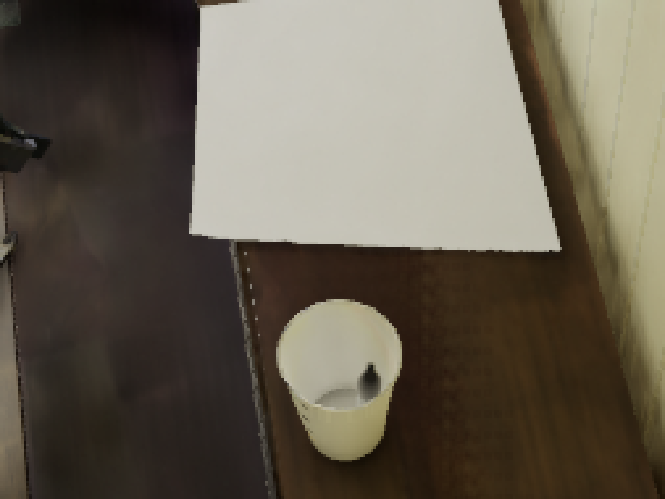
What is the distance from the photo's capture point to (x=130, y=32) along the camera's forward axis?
1912 mm

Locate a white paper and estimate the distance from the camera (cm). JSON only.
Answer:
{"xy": [364, 87], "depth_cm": 153.5}

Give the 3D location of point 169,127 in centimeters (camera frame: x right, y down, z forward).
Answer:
(-16.7, -12.5, 184.4)

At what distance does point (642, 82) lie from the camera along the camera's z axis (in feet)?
4.195

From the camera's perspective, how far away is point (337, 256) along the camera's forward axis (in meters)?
1.451

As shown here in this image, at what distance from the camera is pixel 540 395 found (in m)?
1.376

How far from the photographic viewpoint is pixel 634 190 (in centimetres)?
135.9

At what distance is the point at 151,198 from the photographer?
179.9 centimetres

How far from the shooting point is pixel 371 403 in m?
1.254

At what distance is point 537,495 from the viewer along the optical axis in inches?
52.46

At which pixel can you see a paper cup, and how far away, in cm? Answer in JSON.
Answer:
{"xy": [321, 342], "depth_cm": 133.1}

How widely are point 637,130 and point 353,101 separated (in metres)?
0.291

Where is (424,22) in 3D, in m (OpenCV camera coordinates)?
(0.077, -0.194, 1.568)

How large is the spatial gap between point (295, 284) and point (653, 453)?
310 millimetres
